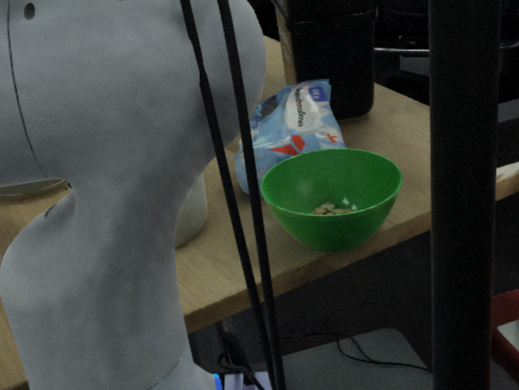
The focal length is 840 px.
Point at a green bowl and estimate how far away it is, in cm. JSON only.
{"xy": [312, 175], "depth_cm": 101.7}
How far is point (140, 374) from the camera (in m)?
0.52
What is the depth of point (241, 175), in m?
1.07
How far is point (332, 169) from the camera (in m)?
1.01
